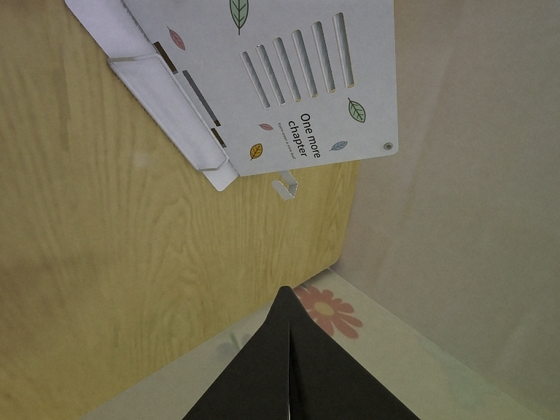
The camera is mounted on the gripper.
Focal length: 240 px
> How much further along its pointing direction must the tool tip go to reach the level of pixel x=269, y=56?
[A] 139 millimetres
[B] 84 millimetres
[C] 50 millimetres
[A] 139 millimetres
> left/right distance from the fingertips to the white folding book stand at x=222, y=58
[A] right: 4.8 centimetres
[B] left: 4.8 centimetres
[B] left: 4.8 centimetres
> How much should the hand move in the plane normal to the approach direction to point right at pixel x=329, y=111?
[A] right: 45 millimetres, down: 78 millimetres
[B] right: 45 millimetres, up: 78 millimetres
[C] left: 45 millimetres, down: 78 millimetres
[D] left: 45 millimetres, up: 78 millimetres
[B] right: 45 millimetres, up: 78 millimetres
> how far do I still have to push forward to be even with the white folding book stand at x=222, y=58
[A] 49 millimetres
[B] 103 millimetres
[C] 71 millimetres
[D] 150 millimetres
[D] 150 millimetres
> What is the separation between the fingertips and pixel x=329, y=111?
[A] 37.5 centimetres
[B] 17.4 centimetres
[B] 17.4 centimetres
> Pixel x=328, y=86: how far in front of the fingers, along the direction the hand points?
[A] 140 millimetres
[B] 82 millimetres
[A] 140 millimetres
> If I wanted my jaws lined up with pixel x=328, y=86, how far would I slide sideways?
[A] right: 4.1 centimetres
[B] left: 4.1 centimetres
[A] right: 4.1 centimetres
